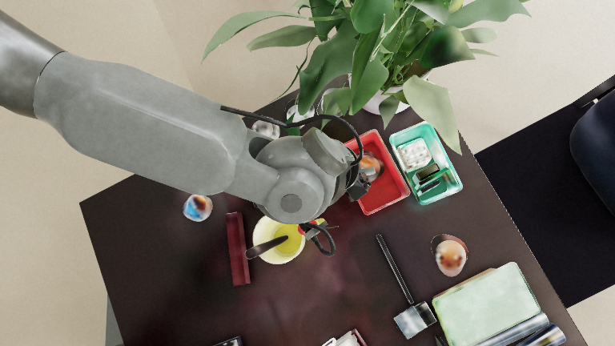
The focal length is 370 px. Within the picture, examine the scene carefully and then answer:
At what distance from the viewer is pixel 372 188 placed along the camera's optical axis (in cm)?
75.0

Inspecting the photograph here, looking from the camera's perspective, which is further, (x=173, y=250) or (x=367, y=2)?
(x=173, y=250)

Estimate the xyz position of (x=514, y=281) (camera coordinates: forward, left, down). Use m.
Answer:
(0.642, -0.363, 0.190)

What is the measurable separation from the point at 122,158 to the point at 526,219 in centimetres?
99.1

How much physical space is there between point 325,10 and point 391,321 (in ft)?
1.843

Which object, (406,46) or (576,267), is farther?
(576,267)

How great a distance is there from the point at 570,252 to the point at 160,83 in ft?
3.420

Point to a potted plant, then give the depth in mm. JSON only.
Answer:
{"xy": [377, 57], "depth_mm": 508}

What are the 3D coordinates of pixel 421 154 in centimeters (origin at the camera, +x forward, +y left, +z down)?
(69.5, -21.7, -3.6)

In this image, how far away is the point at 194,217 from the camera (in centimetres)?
79.5

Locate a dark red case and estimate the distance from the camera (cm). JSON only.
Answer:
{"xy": [243, 271], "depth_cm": 72.6}

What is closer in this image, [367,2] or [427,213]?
[367,2]

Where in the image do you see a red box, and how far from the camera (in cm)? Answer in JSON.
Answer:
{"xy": [382, 191], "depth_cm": 74.6}

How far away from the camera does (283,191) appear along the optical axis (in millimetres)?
359

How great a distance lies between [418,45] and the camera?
523mm

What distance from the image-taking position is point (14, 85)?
309mm

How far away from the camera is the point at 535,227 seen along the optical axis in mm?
961

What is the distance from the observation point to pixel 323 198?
0.378 metres

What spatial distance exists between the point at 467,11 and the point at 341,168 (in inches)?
12.08

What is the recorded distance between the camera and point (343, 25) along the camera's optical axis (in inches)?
21.40
